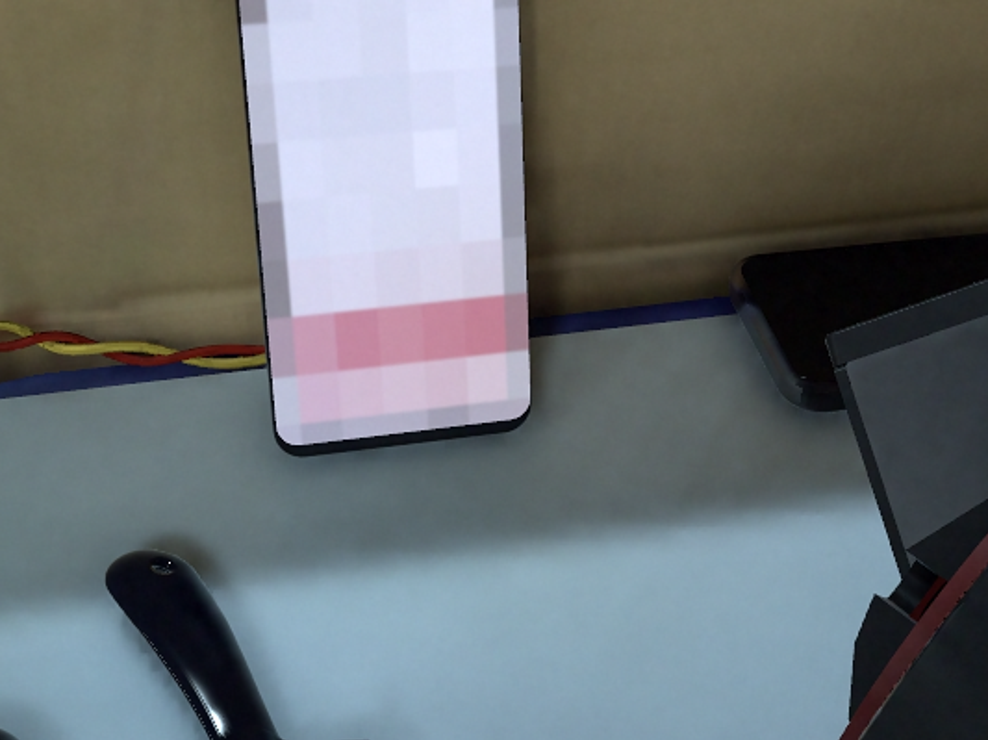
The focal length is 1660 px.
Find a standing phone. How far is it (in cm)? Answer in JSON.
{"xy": [367, 306], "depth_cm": 48.5}
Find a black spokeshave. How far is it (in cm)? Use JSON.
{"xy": [228, 714], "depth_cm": 41.0}
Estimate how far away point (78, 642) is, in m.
0.441
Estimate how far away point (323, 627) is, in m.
0.450
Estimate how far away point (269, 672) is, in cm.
43.7
